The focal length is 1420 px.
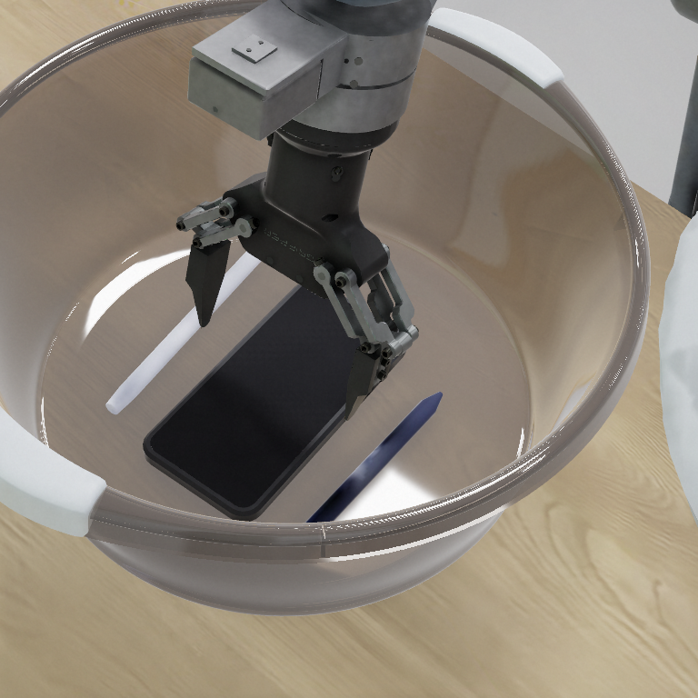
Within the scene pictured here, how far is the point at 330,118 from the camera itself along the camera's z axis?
654mm

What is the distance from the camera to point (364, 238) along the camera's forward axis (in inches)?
28.55

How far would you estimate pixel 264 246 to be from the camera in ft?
2.461

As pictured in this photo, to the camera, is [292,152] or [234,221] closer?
[292,152]

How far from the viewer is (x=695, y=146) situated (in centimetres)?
110.5

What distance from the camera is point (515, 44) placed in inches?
31.89

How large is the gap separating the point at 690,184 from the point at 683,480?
2.407 ft

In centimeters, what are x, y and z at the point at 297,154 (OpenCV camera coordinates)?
(-2.5, -9.4, 68.7)

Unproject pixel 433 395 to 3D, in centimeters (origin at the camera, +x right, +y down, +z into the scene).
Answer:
(5.0, 2.8, 83.6)

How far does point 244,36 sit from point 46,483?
0.212m

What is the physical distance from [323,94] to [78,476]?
0.201 meters

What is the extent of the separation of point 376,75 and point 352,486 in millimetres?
250

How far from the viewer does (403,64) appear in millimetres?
650

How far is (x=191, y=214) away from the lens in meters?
0.784

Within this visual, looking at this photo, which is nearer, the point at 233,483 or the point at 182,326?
the point at 233,483

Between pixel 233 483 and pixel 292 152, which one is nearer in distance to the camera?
pixel 292 152

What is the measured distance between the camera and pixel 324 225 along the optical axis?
2.338ft
